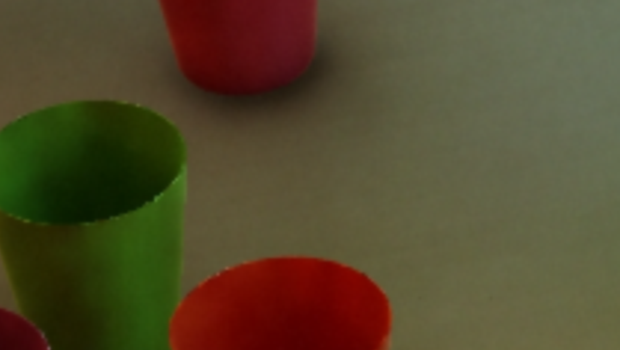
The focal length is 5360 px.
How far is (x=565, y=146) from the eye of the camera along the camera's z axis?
202.3 centimetres

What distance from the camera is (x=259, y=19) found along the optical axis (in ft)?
6.694

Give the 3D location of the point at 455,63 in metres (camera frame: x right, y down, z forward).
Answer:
(0.056, -0.043, 2.073)

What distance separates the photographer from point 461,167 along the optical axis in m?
2.018

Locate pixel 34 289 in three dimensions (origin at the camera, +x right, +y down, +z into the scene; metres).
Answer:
(-0.098, 0.041, 1.901)

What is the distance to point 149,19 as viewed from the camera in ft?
6.944

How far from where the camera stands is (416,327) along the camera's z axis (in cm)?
194.2

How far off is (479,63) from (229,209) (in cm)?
12.7

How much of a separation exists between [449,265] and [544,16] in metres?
0.161

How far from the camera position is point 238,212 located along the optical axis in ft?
6.589

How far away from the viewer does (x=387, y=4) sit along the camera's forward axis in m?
2.110

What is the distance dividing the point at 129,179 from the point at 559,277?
16.1 cm

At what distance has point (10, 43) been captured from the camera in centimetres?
211.2

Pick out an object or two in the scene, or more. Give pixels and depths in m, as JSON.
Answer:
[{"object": "green plastic cup", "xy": [102, 283], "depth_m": 1.891}]
